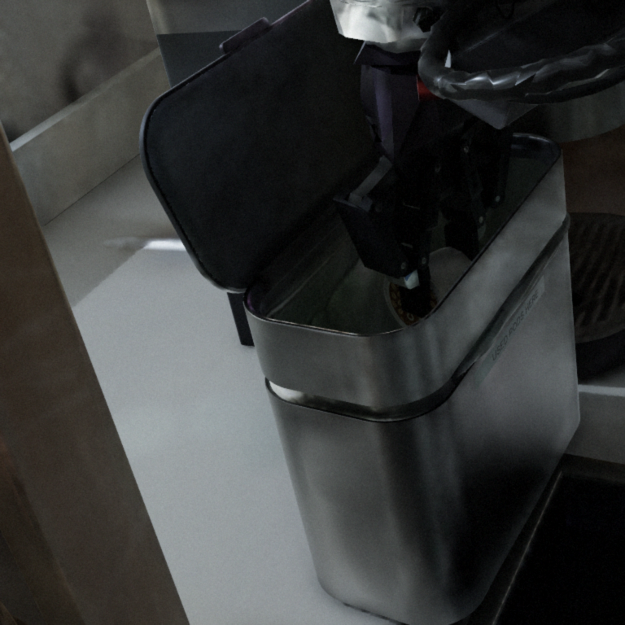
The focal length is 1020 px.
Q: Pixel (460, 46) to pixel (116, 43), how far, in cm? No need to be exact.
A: Around 93 centimetres
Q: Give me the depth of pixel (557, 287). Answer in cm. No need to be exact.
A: Around 66 centimetres
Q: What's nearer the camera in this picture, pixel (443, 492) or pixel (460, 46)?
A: Pixel (460, 46)
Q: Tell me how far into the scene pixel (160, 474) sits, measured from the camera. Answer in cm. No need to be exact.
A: Around 80 centimetres
